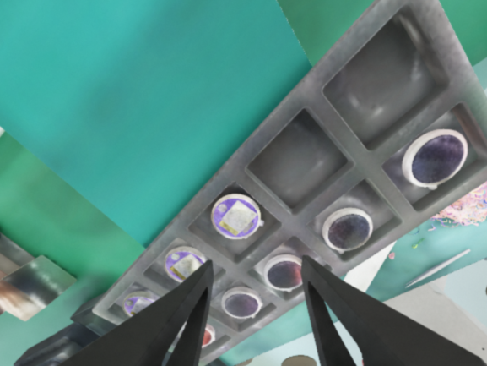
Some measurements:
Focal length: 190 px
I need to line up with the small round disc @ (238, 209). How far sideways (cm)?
Looks like 1.6 centimetres left.
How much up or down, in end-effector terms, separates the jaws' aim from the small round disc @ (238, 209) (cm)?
Looks like 0.7 centimetres up.
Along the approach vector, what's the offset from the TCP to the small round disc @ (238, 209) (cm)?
Something like 6.2 centimetres.
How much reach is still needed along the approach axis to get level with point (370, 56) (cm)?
It's 6.9 centimetres.
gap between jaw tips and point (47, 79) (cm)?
21.3 centimetres from the fingertips.
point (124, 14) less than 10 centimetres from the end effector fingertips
No.
